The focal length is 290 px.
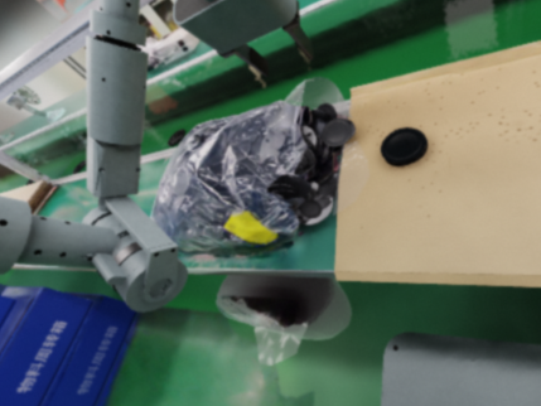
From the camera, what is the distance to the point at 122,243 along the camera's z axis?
334 mm

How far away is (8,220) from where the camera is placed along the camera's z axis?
256 millimetres

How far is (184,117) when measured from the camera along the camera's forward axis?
121.6 centimetres

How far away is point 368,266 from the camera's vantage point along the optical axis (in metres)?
0.45

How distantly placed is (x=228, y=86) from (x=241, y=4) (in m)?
0.81

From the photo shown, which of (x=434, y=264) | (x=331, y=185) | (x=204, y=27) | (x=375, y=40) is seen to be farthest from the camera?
(x=375, y=40)

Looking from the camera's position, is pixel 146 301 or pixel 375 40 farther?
pixel 375 40

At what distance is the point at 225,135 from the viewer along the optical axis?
22.81 inches

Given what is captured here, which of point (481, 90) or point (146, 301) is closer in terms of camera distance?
point (146, 301)

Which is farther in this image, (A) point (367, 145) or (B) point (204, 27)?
(A) point (367, 145)

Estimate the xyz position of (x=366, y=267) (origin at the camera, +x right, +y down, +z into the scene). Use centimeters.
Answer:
(16.0, 10.6, 45.4)

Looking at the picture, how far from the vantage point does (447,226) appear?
416mm

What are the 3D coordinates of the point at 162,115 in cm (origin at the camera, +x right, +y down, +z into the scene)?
(-46.7, -38.9, 136.3)

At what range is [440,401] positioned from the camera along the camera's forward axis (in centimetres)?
61.5

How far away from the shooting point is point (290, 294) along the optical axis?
814mm

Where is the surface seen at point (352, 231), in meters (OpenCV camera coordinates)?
(0.151, 0.051, 0.503)

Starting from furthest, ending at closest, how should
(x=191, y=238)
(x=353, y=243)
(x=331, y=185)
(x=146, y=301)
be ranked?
(x=191, y=238)
(x=331, y=185)
(x=353, y=243)
(x=146, y=301)

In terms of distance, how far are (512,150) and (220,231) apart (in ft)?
1.71

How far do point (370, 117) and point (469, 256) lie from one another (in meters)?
0.36

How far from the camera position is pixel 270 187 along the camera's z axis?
52.7 cm

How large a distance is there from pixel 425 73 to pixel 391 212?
0.33 metres

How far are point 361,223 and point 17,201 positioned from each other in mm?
442

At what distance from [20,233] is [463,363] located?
83.4 centimetres
